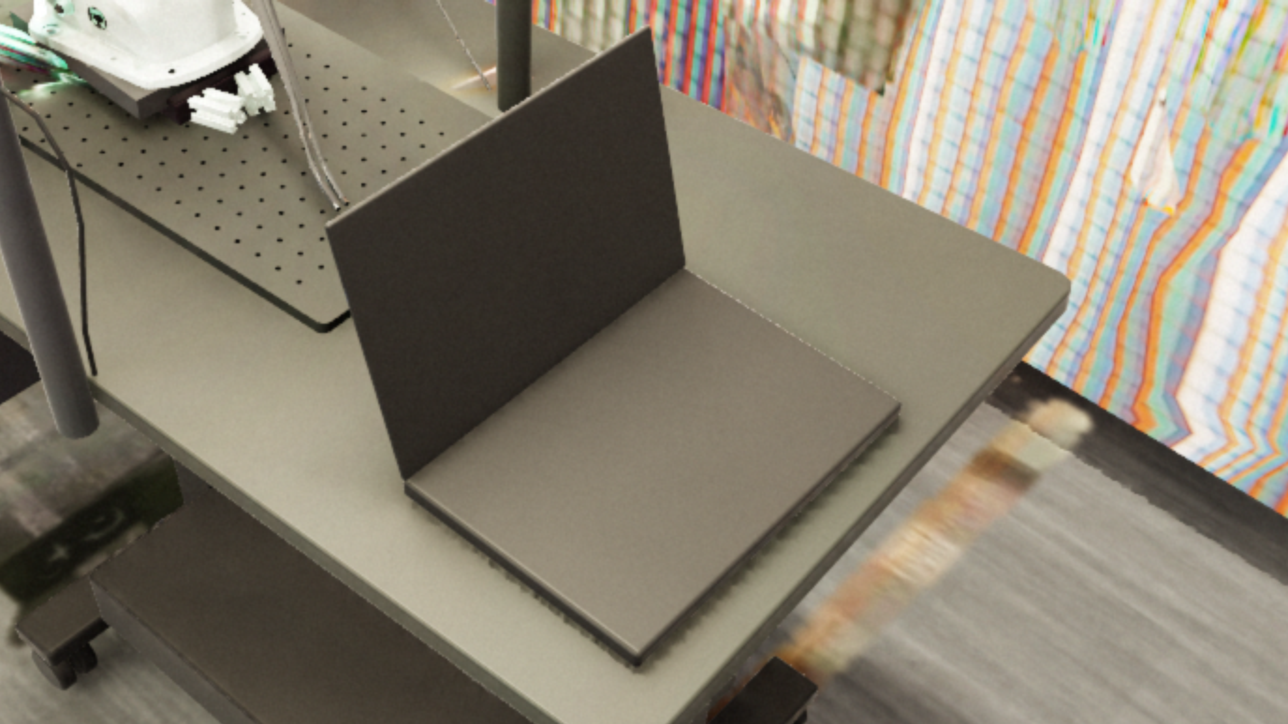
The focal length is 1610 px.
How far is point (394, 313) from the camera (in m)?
1.164
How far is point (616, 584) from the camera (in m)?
1.185
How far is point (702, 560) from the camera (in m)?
1.207
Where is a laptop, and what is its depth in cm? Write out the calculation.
Location: (493, 416)
Edge pixels: (452, 146), (736, 572)
Span in pixels = √((736 - 452)² + (572 - 146)²) = 512 px
Real span ≈ 37.8 cm
Distance from the camera = focal length × real span / span in pixels = 1610 × 37.8 / 512 = 118.9 cm
